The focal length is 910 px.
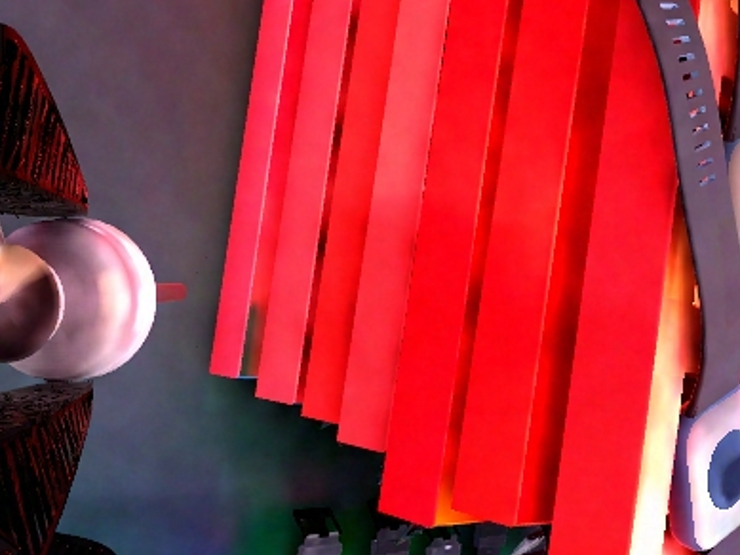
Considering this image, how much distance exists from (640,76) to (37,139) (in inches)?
6.41

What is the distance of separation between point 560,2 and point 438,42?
5.2cm

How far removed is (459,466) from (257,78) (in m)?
0.20

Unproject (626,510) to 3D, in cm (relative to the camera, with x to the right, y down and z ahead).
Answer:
(6.8, 6.2, 24.0)

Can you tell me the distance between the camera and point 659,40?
8.80 inches

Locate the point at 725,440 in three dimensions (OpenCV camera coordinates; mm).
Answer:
(102, 47, 261)

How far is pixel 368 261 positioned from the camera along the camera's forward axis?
32.7 centimetres

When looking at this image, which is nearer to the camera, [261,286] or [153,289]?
[153,289]

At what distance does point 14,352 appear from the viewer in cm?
17.3

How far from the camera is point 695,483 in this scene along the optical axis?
0.26 m

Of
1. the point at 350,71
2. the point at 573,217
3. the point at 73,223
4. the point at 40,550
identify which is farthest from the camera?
the point at 350,71

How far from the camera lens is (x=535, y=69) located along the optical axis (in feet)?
0.93

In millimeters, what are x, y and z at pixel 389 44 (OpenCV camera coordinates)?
(7, -89, 345)

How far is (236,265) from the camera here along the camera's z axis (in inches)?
14.96

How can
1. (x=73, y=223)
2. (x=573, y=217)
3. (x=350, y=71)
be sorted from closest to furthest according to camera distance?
1. (x=73, y=223)
2. (x=573, y=217)
3. (x=350, y=71)

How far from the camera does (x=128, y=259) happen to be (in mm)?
196

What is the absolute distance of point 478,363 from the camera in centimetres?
28.1

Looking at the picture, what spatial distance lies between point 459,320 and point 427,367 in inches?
0.78

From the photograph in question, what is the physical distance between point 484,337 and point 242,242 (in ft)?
0.45

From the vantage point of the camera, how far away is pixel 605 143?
25.6cm

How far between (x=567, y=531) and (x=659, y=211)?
0.09 meters

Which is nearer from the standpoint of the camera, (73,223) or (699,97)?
(73,223)

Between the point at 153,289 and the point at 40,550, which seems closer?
the point at 40,550
